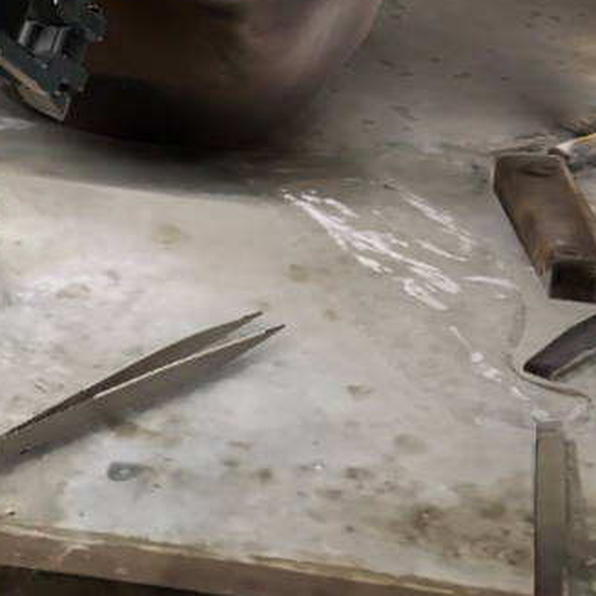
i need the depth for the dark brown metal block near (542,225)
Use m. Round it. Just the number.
1.2
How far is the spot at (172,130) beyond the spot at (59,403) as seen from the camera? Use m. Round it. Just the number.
0.2
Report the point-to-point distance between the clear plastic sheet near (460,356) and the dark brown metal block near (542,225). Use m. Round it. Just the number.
0.1
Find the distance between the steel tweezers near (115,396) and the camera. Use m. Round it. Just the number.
1.0
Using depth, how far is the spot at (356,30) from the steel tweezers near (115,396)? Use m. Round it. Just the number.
0.3
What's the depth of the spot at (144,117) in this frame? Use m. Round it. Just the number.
1.2
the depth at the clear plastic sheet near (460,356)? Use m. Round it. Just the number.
1.1
